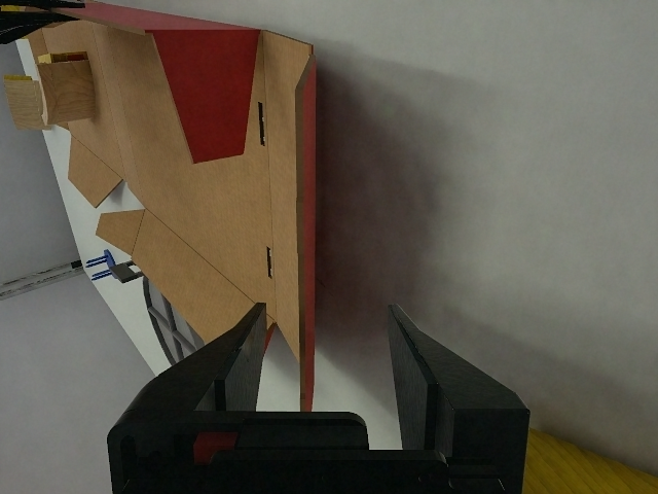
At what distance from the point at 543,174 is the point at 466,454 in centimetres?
9.2

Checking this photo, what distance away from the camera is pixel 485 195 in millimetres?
171

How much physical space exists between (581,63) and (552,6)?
1.9 centimetres

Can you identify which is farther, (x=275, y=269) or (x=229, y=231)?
(x=229, y=231)

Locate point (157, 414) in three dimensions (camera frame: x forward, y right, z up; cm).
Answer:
(10.8, -4.1, -4.0)

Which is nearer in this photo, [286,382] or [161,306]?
[286,382]

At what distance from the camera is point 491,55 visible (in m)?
0.152

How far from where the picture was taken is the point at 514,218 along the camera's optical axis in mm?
165

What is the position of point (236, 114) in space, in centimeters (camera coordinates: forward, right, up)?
(22.3, -4.5, 6.5)

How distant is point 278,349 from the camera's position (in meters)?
0.361

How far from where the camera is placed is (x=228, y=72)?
0.222 m

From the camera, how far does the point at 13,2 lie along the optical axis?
0.945 feet

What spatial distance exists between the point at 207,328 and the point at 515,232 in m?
0.294

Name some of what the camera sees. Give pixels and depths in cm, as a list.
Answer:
- box (193, 100): 21.0 cm
- toy (70, 95): 49.6 cm

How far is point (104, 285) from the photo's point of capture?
0.911m

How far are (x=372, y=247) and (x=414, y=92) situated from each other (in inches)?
3.18

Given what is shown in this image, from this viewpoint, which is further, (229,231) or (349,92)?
(229,231)

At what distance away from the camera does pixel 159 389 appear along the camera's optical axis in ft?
0.391
